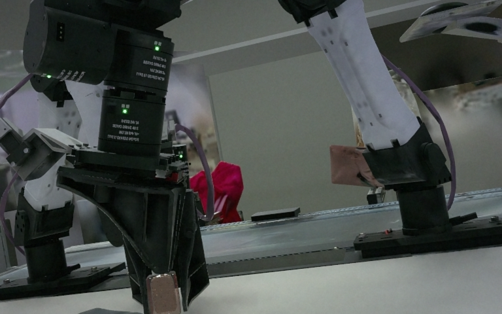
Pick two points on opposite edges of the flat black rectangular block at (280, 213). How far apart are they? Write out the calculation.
Real size ≈ 11.2 cm
Opposite edges: (251, 217), (300, 211)
Apparent size = √((300 − 251)² + (217 − 211)²) = 49 px
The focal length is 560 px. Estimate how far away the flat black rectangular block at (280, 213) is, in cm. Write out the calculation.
Distance = focal length × real size ÷ apparent size = 560 × 11.2 ÷ 49 = 128.0 cm
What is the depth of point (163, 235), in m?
0.491
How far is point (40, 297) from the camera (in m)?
0.893
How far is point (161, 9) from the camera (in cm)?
48.1
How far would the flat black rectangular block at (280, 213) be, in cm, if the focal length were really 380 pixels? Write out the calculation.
Distance = focal length × real size ÷ apparent size = 380 × 11.2 ÷ 49 = 86.9 cm
